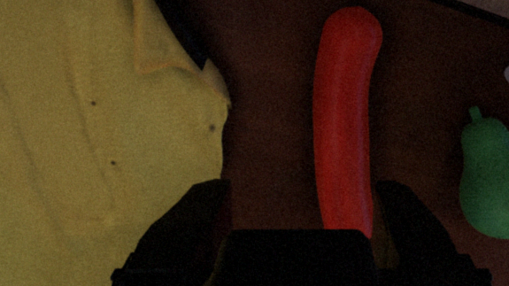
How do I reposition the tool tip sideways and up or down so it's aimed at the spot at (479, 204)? 7.5 centimetres right / 2.1 centimetres down.
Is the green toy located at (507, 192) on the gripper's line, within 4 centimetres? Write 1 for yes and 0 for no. 0
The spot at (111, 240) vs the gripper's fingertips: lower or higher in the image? Lower.
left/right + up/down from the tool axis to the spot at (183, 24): 4.9 centimetres left / 5.3 centimetres up.
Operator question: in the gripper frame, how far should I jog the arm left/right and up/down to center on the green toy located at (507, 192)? 8.4 centimetres right / 1.3 centimetres down.
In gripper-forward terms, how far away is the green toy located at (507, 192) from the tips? 2.8 centimetres.
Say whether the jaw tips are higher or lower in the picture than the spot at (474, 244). Higher.
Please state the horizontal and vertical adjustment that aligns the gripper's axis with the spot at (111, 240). 10.1 centimetres left / 6.3 centimetres down.
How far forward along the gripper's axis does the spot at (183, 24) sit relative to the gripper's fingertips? 5.1 centimetres.
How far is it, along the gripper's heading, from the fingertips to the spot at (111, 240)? 6.1 centimetres.
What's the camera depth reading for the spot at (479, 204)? 19.3 centimetres.
